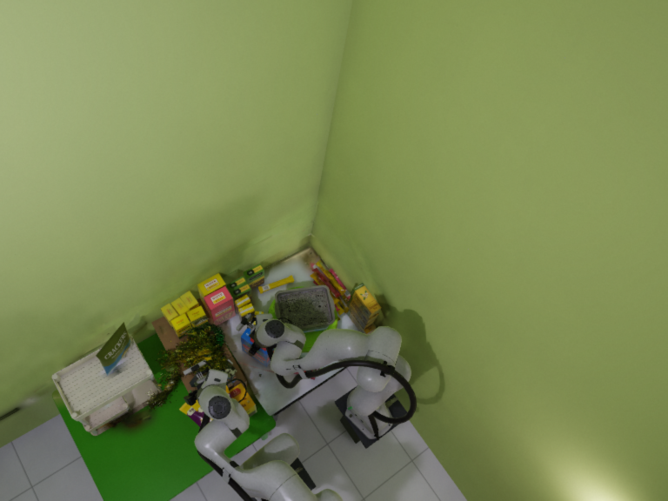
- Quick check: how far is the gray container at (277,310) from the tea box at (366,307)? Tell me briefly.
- Around 0.38 m.
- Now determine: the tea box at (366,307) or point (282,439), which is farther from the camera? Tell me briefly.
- The tea box at (366,307) lies farther out.
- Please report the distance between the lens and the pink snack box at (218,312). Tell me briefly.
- About 2.41 m.
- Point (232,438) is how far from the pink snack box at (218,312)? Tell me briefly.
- approx 0.76 m
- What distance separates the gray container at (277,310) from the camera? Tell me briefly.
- Maybe 2.42 m.
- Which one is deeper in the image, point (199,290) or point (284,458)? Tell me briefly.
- It's point (199,290).
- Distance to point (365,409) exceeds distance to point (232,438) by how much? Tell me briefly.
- Approximately 0.31 m.
